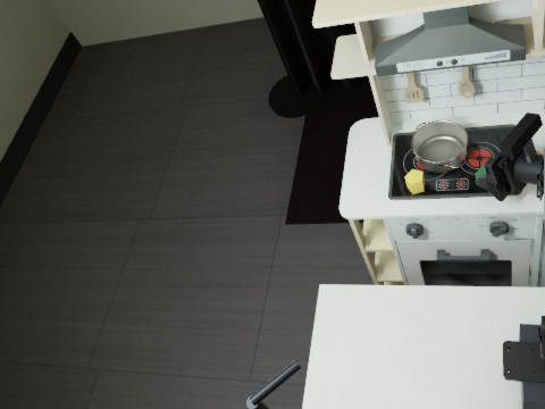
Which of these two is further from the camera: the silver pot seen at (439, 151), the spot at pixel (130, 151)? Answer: The spot at pixel (130, 151) is the more distant one.
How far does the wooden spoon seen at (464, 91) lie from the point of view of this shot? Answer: About 1.24 m from the camera.
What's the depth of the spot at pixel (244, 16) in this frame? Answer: Somewhere near 2.78 m.
